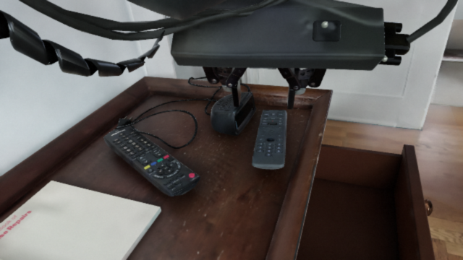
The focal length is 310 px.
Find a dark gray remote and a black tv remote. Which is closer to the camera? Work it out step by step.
Dark gray remote: at (275, 132), depth ≈ 49.6 cm
Black tv remote: at (170, 173), depth ≈ 42.7 cm
Comparison: 42.7 < 49.6
Closer to the camera: black tv remote
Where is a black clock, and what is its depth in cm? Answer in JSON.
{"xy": [228, 122], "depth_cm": 52.5}
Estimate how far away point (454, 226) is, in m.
1.11
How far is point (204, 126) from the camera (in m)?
0.57
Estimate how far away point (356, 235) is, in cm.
48.9
